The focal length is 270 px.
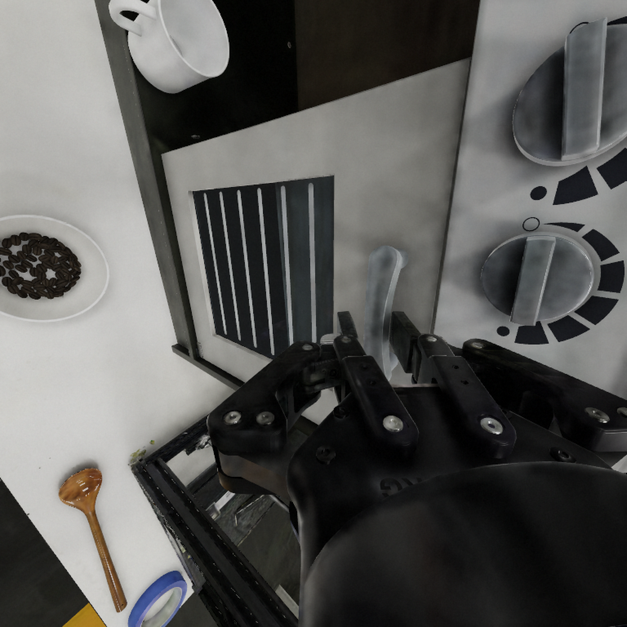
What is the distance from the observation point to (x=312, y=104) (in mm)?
464

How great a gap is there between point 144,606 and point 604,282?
829mm

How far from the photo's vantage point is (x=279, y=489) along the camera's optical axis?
0.249 feet

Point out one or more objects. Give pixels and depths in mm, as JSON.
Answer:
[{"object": "brown spoon", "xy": [89, 485], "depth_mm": 410}, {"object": "blue tape roll", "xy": [157, 620], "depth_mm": 556}, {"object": "white bowl", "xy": [77, 299], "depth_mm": 342}, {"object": "hob knob", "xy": [561, 277], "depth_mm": 120}, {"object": "white mug", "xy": [170, 63], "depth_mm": 268}]

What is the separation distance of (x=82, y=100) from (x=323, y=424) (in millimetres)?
471

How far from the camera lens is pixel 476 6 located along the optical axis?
30.6 centimetres

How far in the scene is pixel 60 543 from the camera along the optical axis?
40.2 cm

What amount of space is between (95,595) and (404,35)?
986 mm

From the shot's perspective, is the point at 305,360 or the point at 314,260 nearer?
the point at 305,360

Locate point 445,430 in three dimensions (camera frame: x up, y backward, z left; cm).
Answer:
(-3.4, -7.9, -3.8)

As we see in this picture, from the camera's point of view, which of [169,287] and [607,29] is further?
[169,287]

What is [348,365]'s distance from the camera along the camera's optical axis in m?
0.099

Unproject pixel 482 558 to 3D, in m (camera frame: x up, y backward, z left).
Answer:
(-0.028, -0.031, -0.019)

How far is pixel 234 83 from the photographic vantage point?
15.13 inches

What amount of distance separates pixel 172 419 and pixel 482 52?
23.66 inches

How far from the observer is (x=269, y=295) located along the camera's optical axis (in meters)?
0.288

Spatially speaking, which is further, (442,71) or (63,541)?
(63,541)

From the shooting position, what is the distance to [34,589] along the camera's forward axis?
1.128 meters
